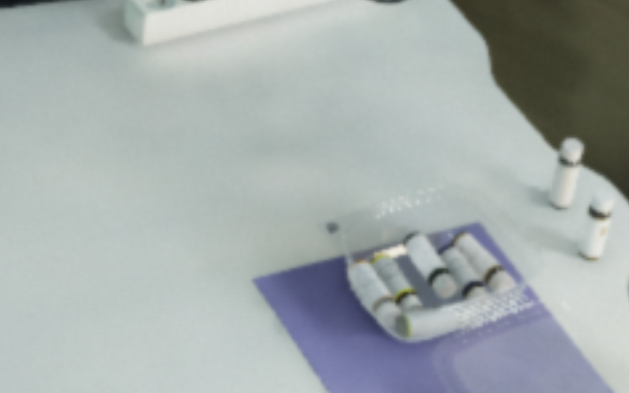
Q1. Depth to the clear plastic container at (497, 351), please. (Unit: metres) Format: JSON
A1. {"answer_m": 2.41}

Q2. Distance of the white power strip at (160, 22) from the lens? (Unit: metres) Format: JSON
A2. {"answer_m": 2.77}

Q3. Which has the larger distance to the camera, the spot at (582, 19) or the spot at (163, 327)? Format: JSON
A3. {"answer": "spot at (582, 19)"}

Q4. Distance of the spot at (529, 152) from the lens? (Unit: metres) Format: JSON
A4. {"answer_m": 2.72}

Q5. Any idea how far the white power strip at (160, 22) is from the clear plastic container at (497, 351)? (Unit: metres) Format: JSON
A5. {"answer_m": 0.60}

